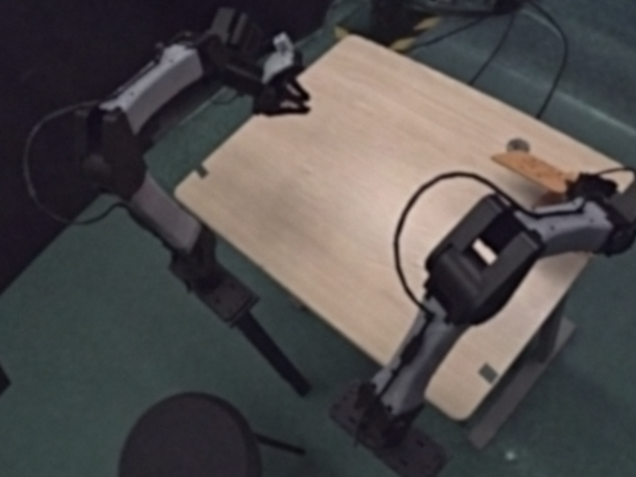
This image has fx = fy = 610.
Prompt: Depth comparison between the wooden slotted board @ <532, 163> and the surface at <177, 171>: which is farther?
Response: surface at <177, 171>

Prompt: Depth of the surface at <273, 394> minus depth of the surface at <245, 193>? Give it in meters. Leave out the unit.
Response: 0.46

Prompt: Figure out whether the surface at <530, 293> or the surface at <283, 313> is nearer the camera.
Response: surface at <530, 293>

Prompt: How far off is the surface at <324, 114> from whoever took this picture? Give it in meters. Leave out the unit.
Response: 1.36

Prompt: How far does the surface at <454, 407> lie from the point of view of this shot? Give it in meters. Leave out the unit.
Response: 0.94

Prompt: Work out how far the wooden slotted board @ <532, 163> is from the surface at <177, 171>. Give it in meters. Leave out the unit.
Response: 1.60

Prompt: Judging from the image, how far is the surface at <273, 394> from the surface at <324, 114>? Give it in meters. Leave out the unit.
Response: 0.84

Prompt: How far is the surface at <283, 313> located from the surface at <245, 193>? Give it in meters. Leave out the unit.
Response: 0.68

